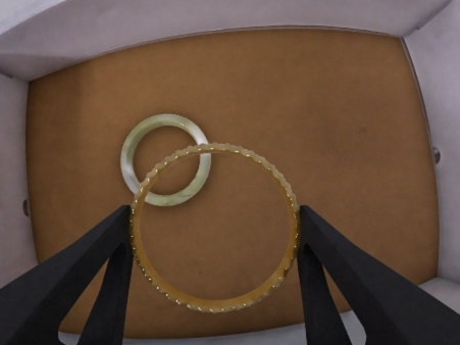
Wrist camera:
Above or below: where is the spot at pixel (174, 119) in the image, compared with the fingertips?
In the image, the spot at pixel (174, 119) is above the fingertips.
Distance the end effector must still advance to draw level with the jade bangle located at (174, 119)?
The jade bangle located at (174, 119) is 5.0 inches ahead.
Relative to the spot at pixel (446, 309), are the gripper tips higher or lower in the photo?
The gripper tips are higher in the photo.
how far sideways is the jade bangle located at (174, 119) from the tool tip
Probably 1.4 inches left.
